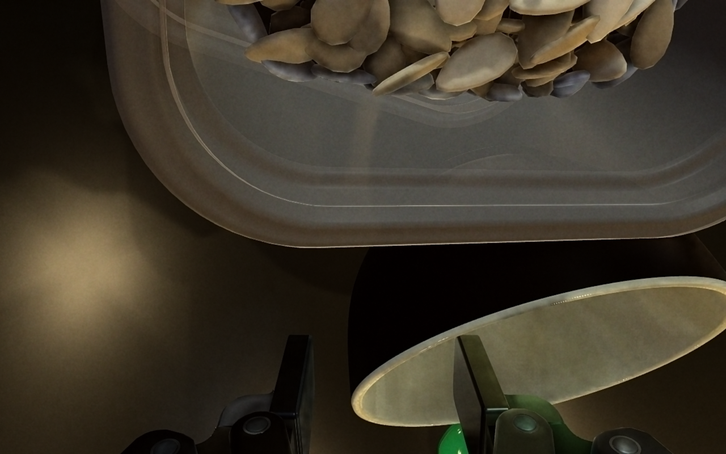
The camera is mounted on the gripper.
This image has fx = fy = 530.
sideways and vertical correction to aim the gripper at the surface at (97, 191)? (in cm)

left by 8.8 cm, up by 4.7 cm

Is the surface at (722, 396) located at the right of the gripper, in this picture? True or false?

true

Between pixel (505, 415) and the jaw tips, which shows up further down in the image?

pixel (505, 415)

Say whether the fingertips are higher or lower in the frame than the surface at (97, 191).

lower

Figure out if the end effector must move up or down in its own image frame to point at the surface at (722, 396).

down

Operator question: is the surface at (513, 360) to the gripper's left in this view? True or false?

false

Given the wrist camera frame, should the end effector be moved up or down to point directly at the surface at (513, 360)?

down

